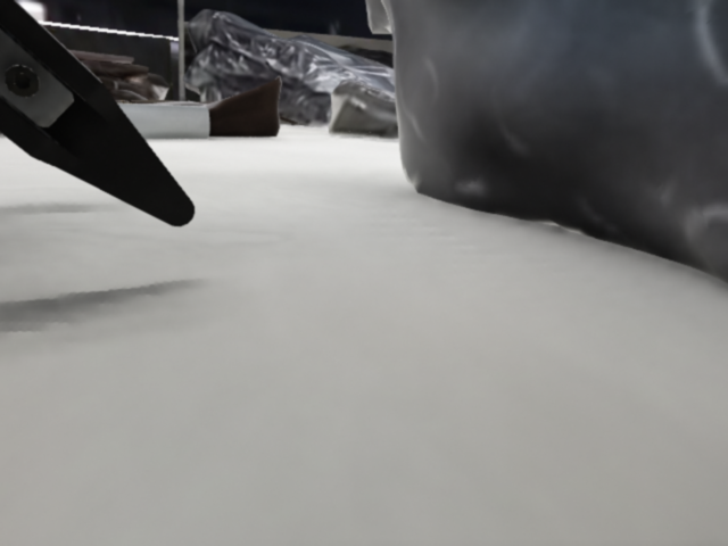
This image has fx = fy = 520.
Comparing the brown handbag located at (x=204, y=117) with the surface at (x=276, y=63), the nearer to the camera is the brown handbag located at (x=204, y=117).
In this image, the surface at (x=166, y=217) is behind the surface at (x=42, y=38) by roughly 2.9 centimeters.
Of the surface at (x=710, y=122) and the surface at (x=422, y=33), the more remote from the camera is the surface at (x=422, y=33).
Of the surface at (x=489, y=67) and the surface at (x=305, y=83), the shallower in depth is the surface at (x=489, y=67).
